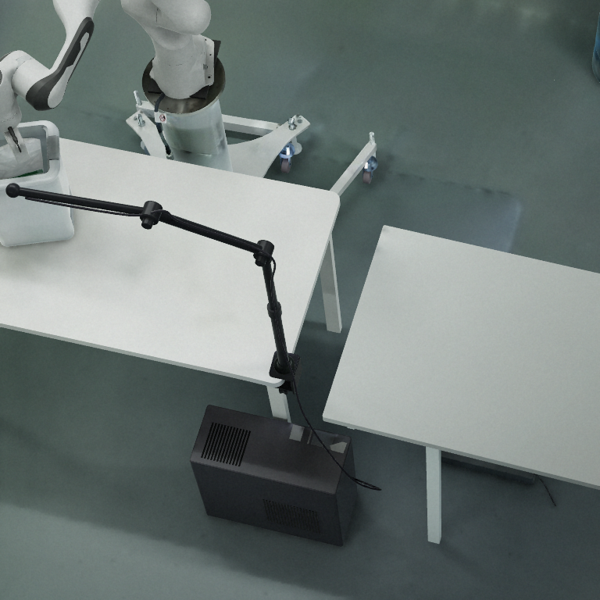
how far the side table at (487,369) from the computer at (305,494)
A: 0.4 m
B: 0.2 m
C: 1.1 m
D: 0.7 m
D
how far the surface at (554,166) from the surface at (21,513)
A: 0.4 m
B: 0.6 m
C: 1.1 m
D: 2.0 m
D
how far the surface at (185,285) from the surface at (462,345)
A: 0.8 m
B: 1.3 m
A
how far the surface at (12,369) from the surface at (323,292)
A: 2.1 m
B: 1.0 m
B
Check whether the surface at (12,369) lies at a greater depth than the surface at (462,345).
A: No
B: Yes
B
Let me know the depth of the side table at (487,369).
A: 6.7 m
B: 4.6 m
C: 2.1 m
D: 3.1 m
B
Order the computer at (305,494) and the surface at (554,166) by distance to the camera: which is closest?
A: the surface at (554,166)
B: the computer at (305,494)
B
